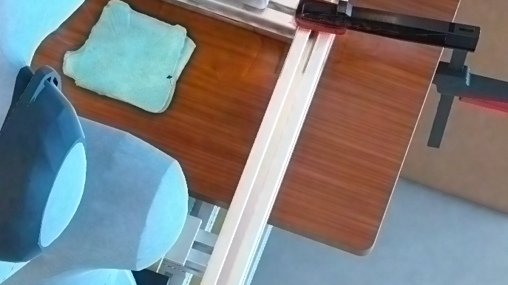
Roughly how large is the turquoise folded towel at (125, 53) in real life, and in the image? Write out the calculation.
True size ~ 11.0 cm
Edges: (88, 38), (178, 76)
Size in the image = sqrt((178 - 88)**2 + (76 - 38)**2) = 98 px
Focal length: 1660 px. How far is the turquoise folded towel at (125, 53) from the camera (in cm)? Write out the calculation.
Distance from the camera = focal length * true size / size in the image = 1660 * 11.0 / 98 = 186.3 cm
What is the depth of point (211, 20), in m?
1.866
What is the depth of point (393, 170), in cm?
178.6
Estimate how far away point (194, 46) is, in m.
1.844
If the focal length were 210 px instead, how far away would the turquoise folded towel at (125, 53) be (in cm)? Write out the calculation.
Distance from the camera = focal length * true size / size in the image = 210 * 11.0 / 98 = 23.6 cm
